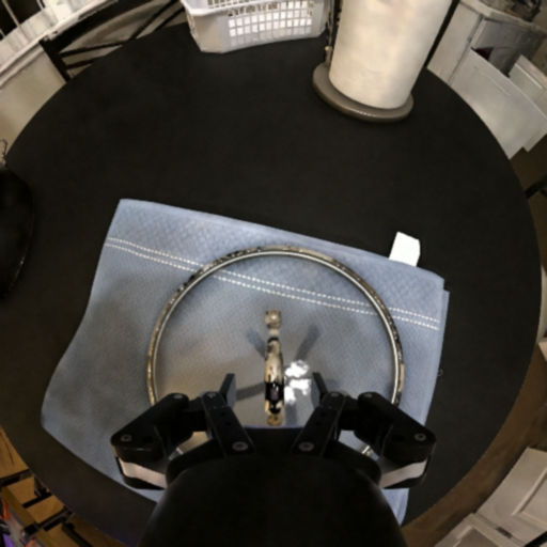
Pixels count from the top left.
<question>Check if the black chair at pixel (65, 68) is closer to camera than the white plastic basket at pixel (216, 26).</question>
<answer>No</answer>
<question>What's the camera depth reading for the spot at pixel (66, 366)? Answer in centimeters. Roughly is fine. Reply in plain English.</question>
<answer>Estimated at 23 cm.</answer>
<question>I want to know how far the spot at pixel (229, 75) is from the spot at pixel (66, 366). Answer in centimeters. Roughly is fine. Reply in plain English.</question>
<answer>Estimated: 48 cm.</answer>
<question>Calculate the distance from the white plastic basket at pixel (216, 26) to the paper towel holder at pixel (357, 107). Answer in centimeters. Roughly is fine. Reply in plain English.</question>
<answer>Around 29 cm, point to point.</answer>
